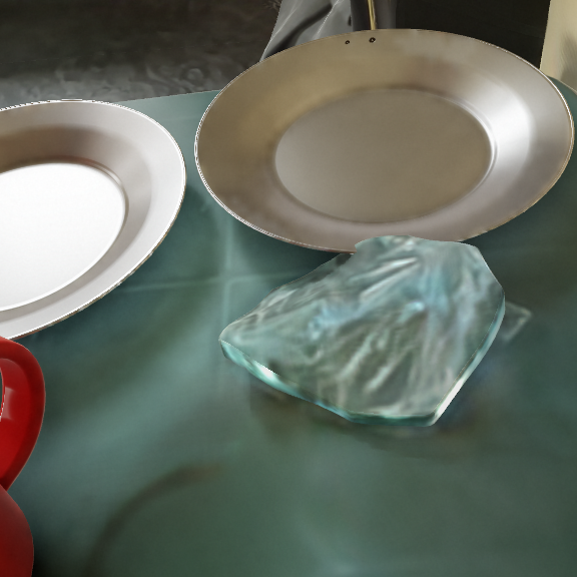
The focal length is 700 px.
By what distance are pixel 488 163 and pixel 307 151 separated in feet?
0.356

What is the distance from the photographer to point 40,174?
0.445 meters

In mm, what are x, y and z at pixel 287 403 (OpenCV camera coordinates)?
(0, 51, 309)

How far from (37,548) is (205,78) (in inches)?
65.68

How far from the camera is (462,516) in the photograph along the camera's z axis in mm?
265

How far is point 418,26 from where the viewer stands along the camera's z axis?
548 mm

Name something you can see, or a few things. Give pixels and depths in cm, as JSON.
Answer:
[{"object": "clear blue plastic bag", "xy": [358, 340], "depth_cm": 30.1}, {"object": "metal plate", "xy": [414, 97], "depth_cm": 45.4}]

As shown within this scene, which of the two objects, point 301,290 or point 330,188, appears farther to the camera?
point 330,188

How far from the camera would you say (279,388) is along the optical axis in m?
0.312

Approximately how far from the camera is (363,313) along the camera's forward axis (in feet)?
0.997

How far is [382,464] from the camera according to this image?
0.284 m

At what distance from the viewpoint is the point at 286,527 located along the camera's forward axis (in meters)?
0.271

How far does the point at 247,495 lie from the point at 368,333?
84 millimetres

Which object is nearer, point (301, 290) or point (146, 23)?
point (301, 290)

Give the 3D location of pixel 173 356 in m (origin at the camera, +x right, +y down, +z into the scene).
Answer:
(-0.055, 0.032, 0.335)

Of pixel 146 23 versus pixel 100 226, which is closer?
pixel 100 226

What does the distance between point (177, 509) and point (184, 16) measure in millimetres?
2007

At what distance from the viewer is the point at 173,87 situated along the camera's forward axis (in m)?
1.800
